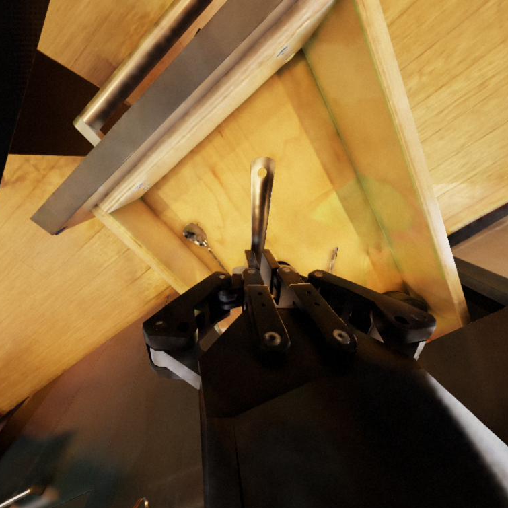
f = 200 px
The gap from the gripper tips to the bar spoon @ [200, 235] is around 13.4 cm.
